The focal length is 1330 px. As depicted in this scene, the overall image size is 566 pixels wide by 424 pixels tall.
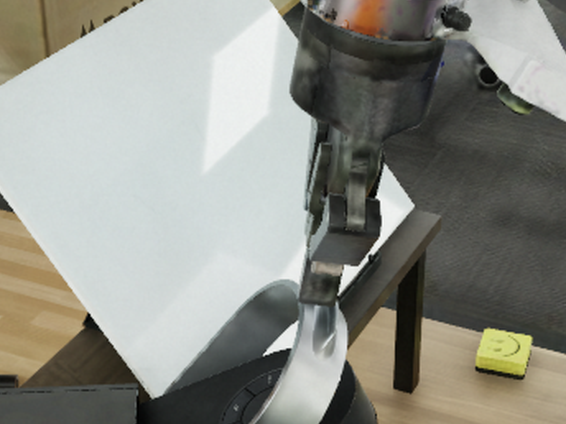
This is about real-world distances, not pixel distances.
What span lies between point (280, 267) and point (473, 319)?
1.672m

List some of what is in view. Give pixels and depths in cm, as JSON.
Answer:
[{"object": "black stand", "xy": [366, 304], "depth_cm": 113.7}, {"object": "yellow square block", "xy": [515, 350], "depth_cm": 137.2}]

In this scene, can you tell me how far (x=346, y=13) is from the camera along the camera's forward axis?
2.096 ft

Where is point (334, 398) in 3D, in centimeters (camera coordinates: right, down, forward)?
(3.1, 10.9, 79.1)

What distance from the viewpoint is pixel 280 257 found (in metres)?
1.102

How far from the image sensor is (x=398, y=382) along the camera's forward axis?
134.4 cm

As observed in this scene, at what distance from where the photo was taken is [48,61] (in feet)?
3.303

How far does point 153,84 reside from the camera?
3.537 ft

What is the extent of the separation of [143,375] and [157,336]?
35 millimetres

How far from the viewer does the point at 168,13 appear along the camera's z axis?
1126 millimetres

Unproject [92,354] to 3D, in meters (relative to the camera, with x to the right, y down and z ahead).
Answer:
(-0.152, 0.113, 1.080)

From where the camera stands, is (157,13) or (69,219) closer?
(69,219)

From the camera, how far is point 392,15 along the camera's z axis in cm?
63.4

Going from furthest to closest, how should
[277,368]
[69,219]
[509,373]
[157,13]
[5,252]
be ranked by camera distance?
[5,252], [509,373], [157,13], [69,219], [277,368]

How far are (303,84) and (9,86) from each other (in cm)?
35.9

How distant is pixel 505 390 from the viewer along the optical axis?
1351 mm

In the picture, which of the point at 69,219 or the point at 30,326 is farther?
the point at 30,326

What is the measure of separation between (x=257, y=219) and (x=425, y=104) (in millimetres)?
432
